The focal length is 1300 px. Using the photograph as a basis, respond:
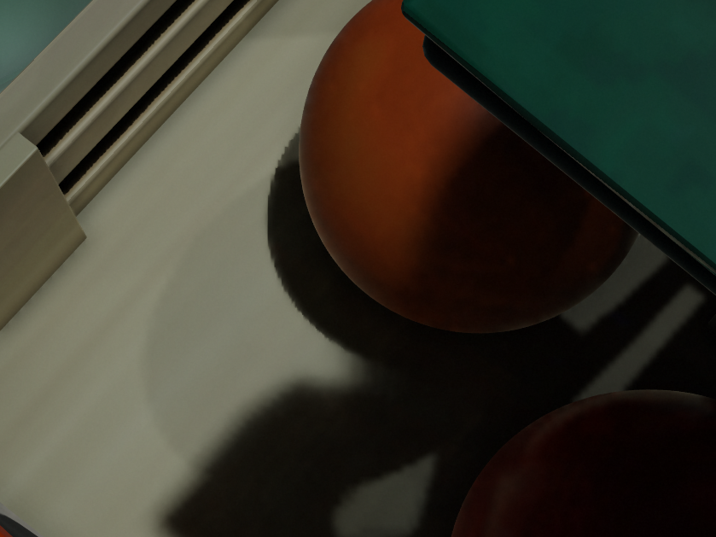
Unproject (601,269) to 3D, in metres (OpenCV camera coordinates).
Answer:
(0.047, 0.000, 0.250)

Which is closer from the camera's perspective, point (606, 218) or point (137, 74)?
point (606, 218)

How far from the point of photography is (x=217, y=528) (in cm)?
27.5

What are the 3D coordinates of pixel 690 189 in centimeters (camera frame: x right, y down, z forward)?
(2.2, -0.5, 8.6)

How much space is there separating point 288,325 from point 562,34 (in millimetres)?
206

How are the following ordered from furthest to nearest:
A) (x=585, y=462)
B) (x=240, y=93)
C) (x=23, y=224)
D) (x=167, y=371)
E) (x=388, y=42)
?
1. (x=240, y=93)
2. (x=167, y=371)
3. (x=23, y=224)
4. (x=388, y=42)
5. (x=585, y=462)

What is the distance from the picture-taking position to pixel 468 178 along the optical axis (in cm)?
23.1

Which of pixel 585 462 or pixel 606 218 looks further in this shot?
pixel 606 218

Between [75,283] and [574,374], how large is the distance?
0.113 m

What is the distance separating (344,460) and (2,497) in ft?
0.241

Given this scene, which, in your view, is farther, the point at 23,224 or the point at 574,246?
the point at 23,224

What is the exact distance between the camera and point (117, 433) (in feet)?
0.925

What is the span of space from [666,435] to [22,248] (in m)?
0.137

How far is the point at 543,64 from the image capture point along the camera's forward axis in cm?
8.8

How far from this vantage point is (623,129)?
87mm

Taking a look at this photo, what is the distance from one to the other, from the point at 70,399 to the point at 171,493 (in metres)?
0.031

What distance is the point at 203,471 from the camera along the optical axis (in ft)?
0.916

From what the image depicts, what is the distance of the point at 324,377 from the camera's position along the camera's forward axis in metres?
0.286

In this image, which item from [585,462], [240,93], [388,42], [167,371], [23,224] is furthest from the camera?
[240,93]

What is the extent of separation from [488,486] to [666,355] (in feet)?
0.240

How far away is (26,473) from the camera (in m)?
0.279

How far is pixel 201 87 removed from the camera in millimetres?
309

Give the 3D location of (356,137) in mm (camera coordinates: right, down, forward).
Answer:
(0, -24, 239)
